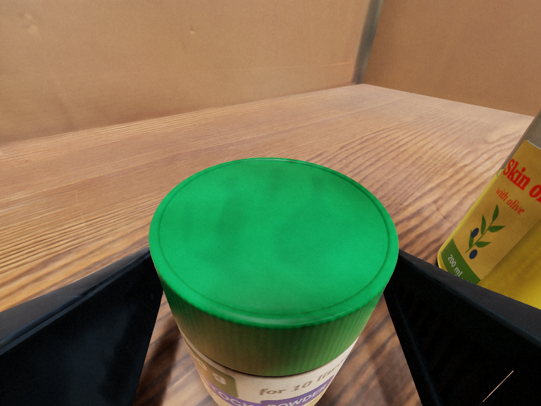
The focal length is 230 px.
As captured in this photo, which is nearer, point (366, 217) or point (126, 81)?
point (366, 217)

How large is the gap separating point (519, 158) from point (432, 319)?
9.3 centimetres

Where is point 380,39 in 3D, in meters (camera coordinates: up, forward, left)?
(0.442, 0.633, -0.296)

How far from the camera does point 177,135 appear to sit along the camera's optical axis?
1.084 ft

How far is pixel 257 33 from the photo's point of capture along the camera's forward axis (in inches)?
16.76

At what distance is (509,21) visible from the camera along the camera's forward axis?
1.503 ft

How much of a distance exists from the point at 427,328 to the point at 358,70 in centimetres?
74.5

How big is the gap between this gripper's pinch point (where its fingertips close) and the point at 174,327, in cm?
6.9

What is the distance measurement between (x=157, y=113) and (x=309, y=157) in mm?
267

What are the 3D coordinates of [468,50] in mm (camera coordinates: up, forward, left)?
(335, 515, -435)

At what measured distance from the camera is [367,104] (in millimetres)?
506

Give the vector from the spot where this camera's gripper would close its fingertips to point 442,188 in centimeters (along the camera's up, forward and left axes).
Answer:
(3.8, 14.0, -17.7)

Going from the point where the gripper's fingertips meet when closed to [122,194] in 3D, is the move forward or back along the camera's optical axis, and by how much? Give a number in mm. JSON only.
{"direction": "forward", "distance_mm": 112}

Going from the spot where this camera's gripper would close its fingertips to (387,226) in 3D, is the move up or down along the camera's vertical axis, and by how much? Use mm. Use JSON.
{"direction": "up", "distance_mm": 17}

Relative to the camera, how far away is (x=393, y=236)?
60mm

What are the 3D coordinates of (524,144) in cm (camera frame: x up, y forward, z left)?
(2.7, 10.8, -11.7)

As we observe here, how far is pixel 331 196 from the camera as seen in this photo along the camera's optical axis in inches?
2.92

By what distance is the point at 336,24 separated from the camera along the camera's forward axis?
533mm

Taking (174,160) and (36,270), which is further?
(174,160)

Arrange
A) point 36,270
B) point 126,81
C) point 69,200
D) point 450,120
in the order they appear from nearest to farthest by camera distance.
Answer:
1. point 36,270
2. point 69,200
3. point 126,81
4. point 450,120

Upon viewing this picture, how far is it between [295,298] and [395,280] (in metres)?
0.06

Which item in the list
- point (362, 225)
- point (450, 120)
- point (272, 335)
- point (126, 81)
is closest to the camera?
point (272, 335)

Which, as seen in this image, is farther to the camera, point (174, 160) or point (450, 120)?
point (450, 120)

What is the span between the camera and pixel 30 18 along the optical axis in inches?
10.00

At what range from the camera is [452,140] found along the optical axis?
1.157 ft

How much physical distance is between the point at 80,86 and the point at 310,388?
1.344ft

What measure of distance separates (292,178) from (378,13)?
0.76 m
